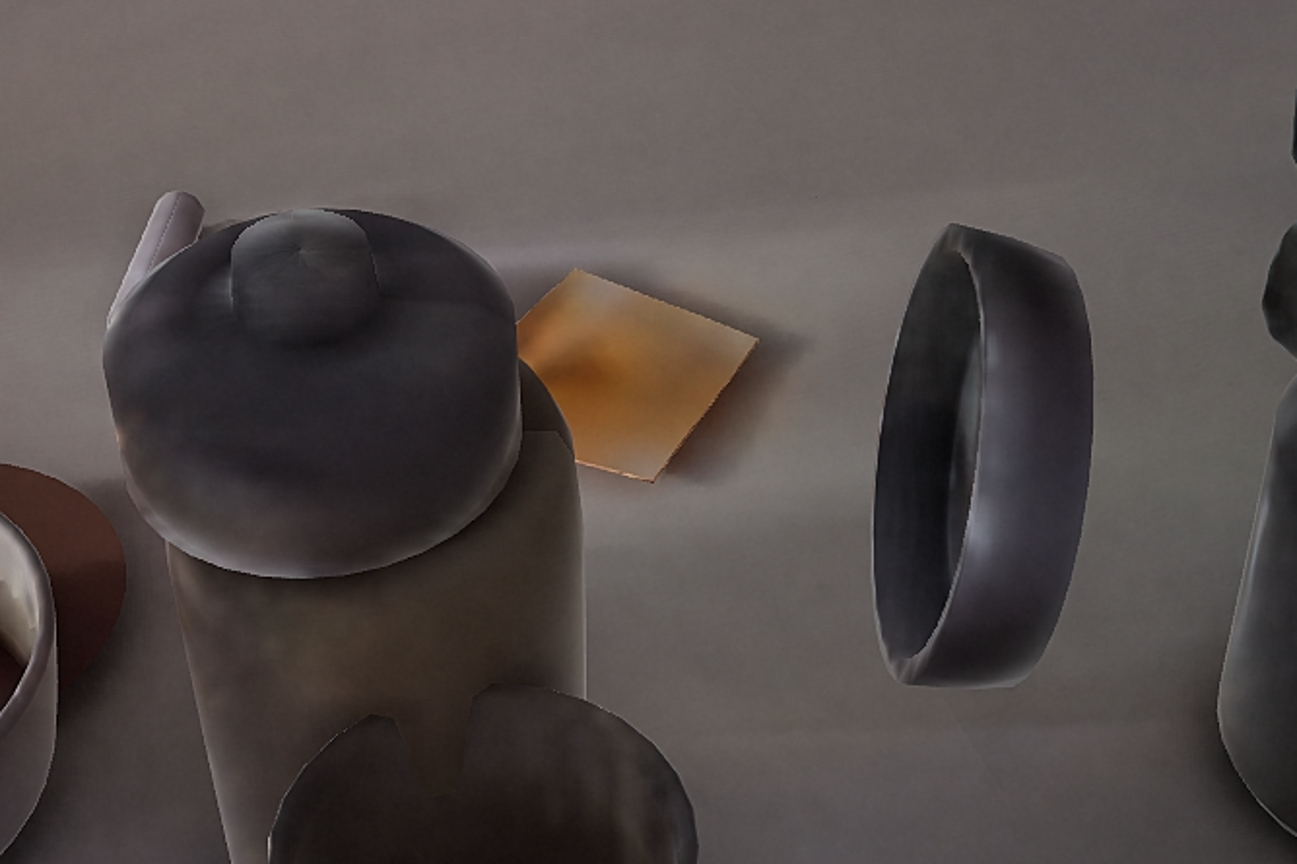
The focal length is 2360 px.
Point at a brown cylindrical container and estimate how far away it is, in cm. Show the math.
Location: (352, 581)
Edge pixels: (280, 214), (441, 795)
Span in the image = √((441 − 280)² + (795 − 214)²) = 603 px
True span ≈ 10.5 cm
Depth = focal length × true span ÷ span in the image = 2360 × 10.5 ÷ 603 = 41.1 cm
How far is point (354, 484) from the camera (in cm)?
36.5
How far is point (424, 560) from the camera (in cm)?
38.1
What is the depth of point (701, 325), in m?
0.618
